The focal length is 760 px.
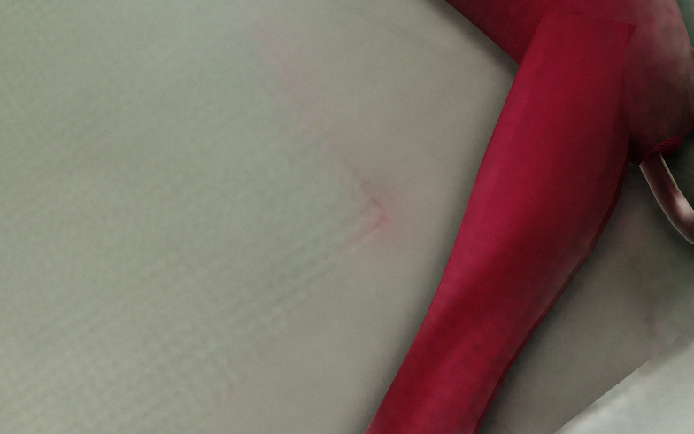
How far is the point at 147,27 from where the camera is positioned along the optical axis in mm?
151

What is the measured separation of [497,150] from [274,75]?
4.7cm

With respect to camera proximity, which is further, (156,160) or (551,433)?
(156,160)

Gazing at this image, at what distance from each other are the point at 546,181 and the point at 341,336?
0.043 m

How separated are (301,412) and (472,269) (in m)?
0.039

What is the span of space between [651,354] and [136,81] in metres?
0.104

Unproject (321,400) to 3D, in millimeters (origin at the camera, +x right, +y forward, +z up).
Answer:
(-4, 128, -31)

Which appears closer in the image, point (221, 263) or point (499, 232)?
point (499, 232)

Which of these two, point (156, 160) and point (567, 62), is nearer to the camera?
point (567, 62)

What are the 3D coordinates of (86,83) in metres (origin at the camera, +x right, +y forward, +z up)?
(-0.051, 0.151, 0.026)

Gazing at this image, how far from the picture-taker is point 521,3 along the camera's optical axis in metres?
0.121

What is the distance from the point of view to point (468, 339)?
0.383 feet

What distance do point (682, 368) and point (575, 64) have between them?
0.048 metres

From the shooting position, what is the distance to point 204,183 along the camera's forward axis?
141mm

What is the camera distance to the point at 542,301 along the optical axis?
11.4cm

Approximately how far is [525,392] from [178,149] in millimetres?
76

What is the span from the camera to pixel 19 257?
14.7 cm

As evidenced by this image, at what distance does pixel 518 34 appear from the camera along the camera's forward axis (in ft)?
0.401

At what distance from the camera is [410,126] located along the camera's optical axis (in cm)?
13.5

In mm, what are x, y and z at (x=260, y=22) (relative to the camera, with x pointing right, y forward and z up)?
(-16, 145, 36)

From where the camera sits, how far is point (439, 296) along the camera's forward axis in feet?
0.392
